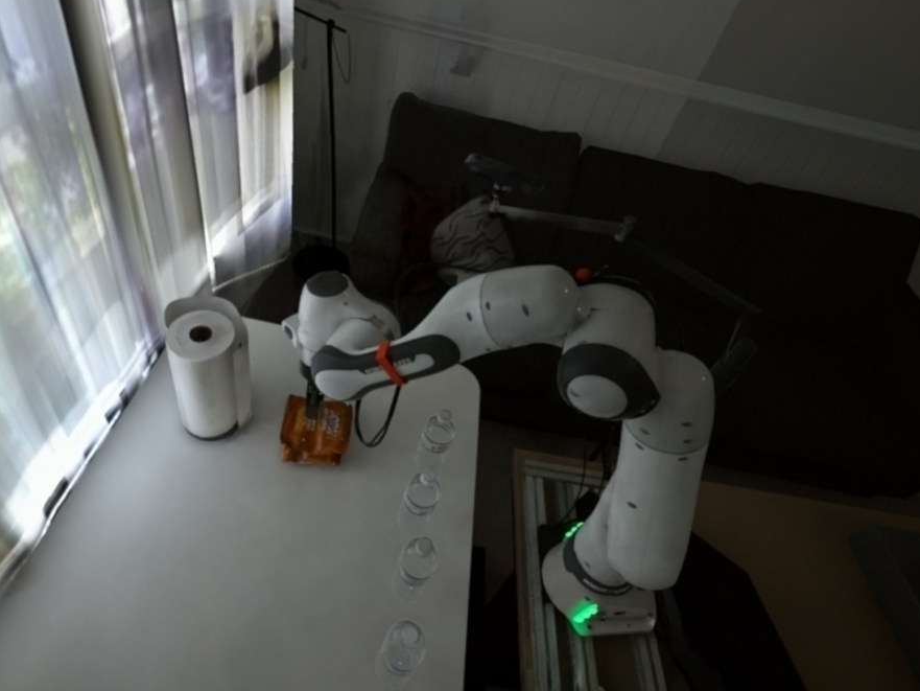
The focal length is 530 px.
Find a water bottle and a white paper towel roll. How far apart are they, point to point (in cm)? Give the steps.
Water bottle: pixel (417, 494), depth ≈ 98.6 cm
White paper towel roll: pixel (207, 413), depth ≈ 109.6 cm
Difference in the image plane ≈ 44.8 cm
Depth difference = 109.6 − 98.6 = 11.0 cm
Total distance = √(difference in the image plane² + depth difference²) = √(44.8² + 11.0²) = 46.1 cm
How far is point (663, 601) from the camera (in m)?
1.113
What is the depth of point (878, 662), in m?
1.092
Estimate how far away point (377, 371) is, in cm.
77.5
